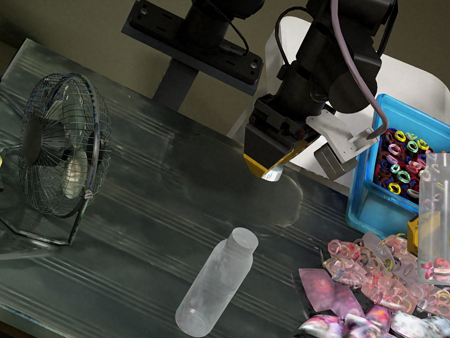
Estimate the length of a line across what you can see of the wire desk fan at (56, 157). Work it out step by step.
True size: about 18.9 cm
Endpoints: (17, 235), (94, 85)
Size in pixels = sqrt((94 - 17)^2 + (235 - 85)^2) = 169 px
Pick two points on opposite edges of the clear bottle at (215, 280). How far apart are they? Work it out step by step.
True size: about 4.5 cm
Endpoints: (200, 271), (235, 292)
Size in pixels = sqrt((235 - 200)^2 + (292 - 271)^2) = 41 px
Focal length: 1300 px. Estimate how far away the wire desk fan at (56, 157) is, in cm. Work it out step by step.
Distance = focal length * true size / size in pixels = 1300 * 18.9 / 169 = 145.4 cm
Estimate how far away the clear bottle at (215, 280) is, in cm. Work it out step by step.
Distance = focal length * true size / size in pixels = 1300 * 4.5 / 41 = 142.7 cm
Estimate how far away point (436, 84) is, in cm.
218.0
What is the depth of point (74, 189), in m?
1.447
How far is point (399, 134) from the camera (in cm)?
189.3
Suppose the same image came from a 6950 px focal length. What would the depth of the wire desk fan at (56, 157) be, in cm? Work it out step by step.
Distance = focal length * true size / size in pixels = 6950 * 18.9 / 169 = 777.2 cm
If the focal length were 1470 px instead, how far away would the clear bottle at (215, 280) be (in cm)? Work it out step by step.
Distance = focal length * true size / size in pixels = 1470 * 4.5 / 41 = 161.3 cm
